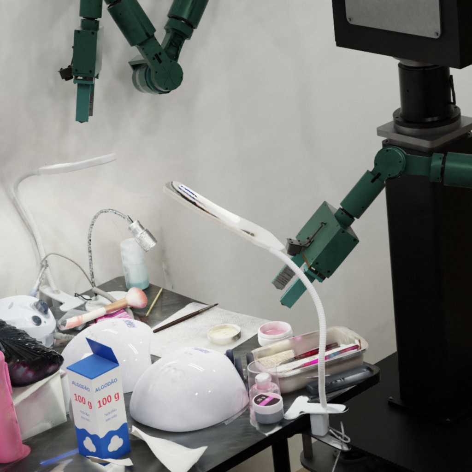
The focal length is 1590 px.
Q: closer to camera: the shallow round dish at <226, 331> or the white blue package at <103, 380>? Format: JSON
A: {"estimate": "white blue package"}
Q: What is the width of the white uv lamp at <163, 393>? I need it in meters. Format: JSON
A: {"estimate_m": 0.19}
Q: From this vantage point, how far off is the dark grey elongated block at <345, 374>? I need it in meters. Format: JSON
A: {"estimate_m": 2.79}
Q: What distance is there between the dark grey elongated block at <345, 374> and the white blue package at <103, 380>? I need it in meters. Format: JSON
A: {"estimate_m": 0.46}
Q: How far away does the white uv lamp at <163, 393> sit from the point where this was shot? I need it in meters. Format: JSON
A: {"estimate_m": 2.70}
